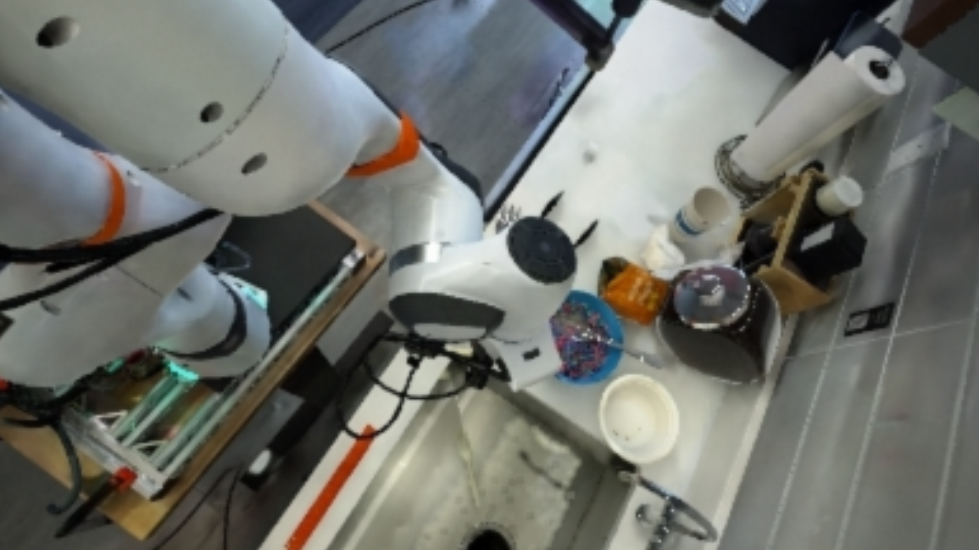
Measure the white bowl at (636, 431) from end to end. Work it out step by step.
Real size ≈ 15.3 cm
Endpoints: (639, 374), (639, 462)
Size in pixels = 462 − 374 = 88 px
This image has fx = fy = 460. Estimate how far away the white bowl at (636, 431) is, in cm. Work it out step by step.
Depth = focal length × real size ÷ size in pixels = 460 × 15.3 ÷ 88 = 80.0 cm
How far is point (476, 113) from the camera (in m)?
2.072
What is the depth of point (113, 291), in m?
0.417
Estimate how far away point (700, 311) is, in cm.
80.4
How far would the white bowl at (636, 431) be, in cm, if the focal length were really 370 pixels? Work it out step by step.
Depth = focal length × real size ÷ size in pixels = 370 × 15.3 ÷ 88 = 64.3 cm
